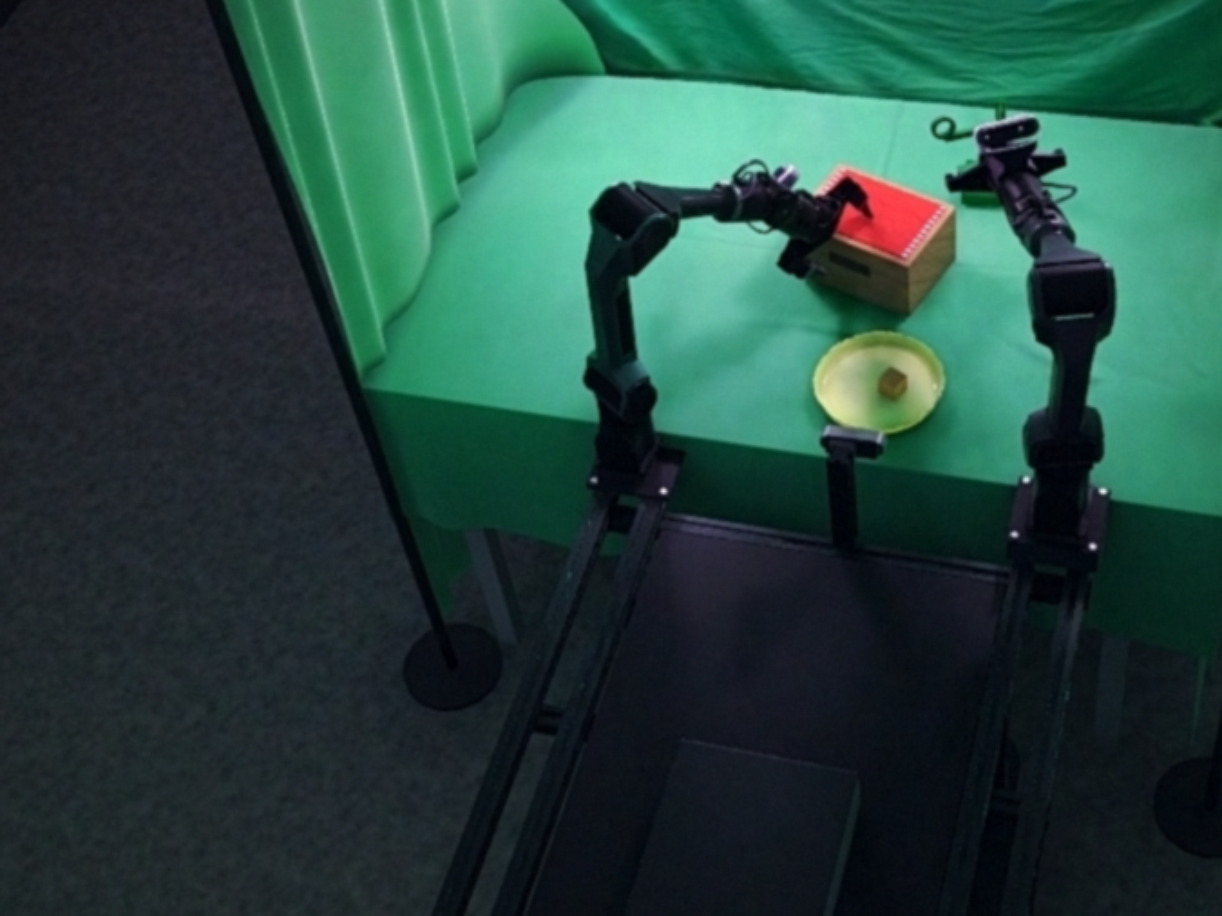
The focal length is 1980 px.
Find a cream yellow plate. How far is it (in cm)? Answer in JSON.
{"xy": [837, 395], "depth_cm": 282.8}
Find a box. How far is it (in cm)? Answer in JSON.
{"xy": [918, 270], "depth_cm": 286.9}
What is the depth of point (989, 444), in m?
2.747
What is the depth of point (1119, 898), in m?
3.099
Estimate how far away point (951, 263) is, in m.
2.969
